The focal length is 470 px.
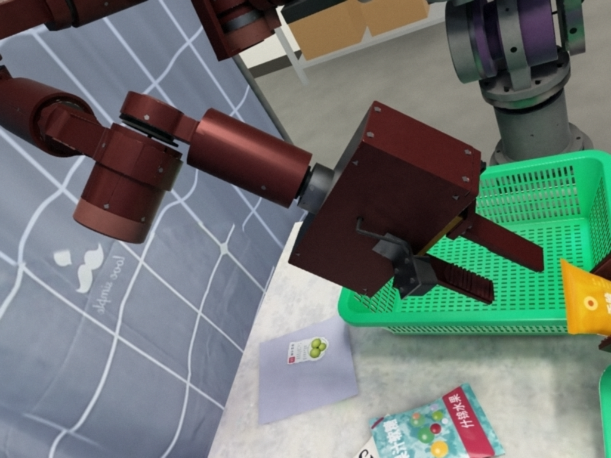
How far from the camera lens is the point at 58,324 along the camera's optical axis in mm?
596

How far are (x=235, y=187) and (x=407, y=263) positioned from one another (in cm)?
72.3

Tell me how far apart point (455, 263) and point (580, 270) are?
0.307m

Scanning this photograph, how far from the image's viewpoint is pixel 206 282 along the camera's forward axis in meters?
0.927

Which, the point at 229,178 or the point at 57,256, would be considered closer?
the point at 229,178

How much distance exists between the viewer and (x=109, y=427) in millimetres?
630

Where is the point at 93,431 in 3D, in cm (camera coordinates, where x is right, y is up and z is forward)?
(-27.7, -26.4, 61.1)

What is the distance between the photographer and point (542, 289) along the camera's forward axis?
24.34 inches

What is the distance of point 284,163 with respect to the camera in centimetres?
33.9

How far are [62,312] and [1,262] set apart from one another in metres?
0.097

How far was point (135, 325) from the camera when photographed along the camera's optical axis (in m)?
0.728

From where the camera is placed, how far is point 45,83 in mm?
674

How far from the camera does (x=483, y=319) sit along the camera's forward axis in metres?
0.525

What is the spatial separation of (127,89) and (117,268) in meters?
0.311

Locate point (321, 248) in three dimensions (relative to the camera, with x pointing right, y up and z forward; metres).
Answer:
(0.013, -0.016, 0.385)

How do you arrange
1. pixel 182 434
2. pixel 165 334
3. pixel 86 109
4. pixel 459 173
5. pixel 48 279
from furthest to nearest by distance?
pixel 165 334 > pixel 182 434 > pixel 48 279 > pixel 86 109 > pixel 459 173

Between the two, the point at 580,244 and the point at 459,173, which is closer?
the point at 459,173
